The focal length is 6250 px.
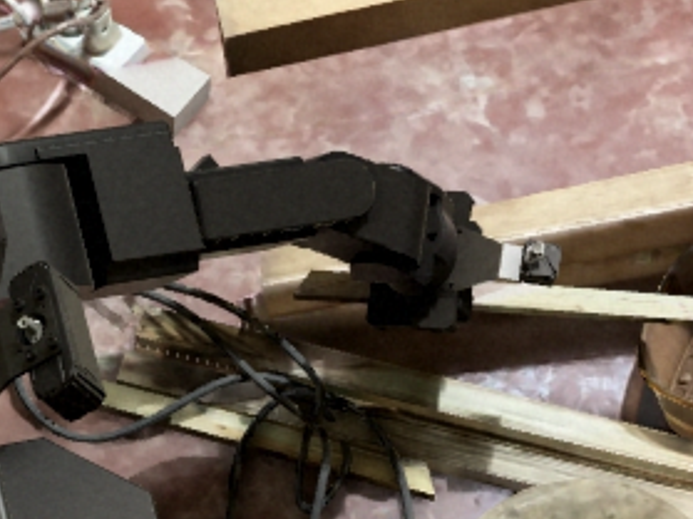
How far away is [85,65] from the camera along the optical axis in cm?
473.2

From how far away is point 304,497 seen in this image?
4.469 m

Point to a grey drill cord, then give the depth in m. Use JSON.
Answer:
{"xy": [321, 408], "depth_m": 4.527}

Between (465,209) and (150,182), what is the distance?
1.041 feet

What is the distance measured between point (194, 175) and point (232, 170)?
0.031 meters

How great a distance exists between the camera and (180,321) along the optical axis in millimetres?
4566

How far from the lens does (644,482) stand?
449.8 centimetres

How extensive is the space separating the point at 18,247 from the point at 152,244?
0.350ft

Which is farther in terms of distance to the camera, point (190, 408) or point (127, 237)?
point (190, 408)

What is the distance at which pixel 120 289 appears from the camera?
165.93 inches

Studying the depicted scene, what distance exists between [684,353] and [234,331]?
33.0cm

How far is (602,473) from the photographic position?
4.503 meters

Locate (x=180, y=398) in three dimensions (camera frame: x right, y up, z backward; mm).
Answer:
(-121, -101, -4551)

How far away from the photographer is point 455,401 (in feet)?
14.832

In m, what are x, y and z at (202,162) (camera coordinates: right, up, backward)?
(-0.098, 0.066, -4.270)

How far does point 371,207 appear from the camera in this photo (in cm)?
430.4

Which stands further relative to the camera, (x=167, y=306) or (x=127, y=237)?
(x=167, y=306)
